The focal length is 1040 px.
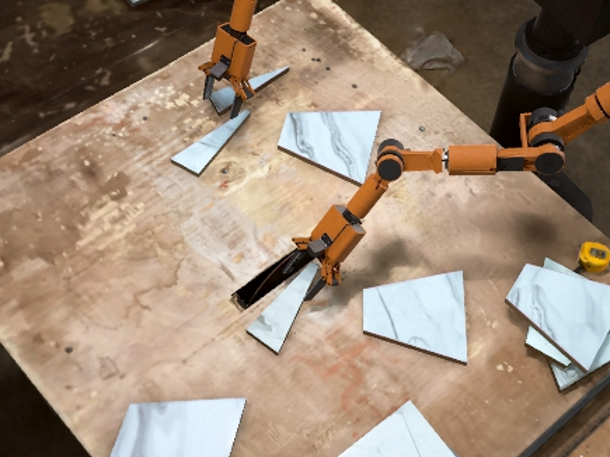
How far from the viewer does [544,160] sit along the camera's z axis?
6.466 feet

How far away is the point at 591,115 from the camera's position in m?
1.956

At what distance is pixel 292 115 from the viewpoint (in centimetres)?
239.1

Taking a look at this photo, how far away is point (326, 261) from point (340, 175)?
0.308 metres

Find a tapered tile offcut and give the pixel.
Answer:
(192, 160)

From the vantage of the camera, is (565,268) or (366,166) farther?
(366,166)

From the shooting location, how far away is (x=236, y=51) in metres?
2.152

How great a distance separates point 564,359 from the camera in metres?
2.057

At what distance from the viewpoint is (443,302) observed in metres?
2.138

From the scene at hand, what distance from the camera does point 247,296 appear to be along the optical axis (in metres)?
2.213

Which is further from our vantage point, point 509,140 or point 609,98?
point 509,140

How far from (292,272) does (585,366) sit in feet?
2.092

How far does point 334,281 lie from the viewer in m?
2.071

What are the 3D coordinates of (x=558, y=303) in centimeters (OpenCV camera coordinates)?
(51.9, 15.3, 210.7)

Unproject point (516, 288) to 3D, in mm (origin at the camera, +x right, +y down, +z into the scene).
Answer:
(436, 123, 2124)

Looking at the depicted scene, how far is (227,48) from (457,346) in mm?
776

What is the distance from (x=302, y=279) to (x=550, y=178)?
3.588 feet

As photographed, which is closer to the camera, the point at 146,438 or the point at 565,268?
the point at 146,438
